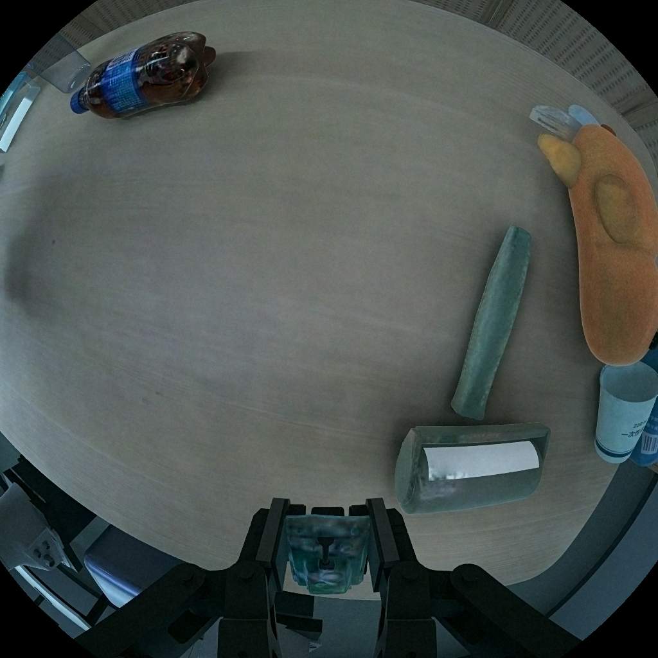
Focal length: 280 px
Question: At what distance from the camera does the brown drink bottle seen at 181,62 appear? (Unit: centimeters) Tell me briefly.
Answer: 11.4 centimetres.

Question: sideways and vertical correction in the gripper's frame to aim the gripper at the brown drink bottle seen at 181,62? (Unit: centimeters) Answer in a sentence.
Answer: Move the gripper 10.8 centimetres to the left and 27.4 centimetres up.

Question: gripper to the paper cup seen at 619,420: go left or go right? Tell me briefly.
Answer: Right.

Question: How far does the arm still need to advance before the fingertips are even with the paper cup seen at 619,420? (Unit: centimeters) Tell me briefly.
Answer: 4.2 centimetres in the pointing direction.

